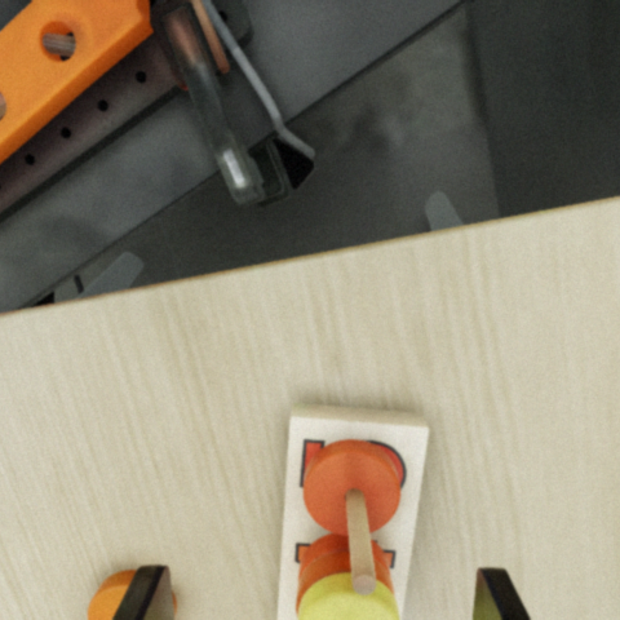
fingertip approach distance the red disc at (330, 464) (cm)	3.9
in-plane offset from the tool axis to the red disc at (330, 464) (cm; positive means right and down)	[+0.2, -0.6]
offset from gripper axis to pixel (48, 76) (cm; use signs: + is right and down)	[-13.3, -15.5]
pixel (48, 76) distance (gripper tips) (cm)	24.5
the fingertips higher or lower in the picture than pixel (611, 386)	lower
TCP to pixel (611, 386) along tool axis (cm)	6.1
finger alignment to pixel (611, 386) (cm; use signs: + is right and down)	[+11.5, -2.6]
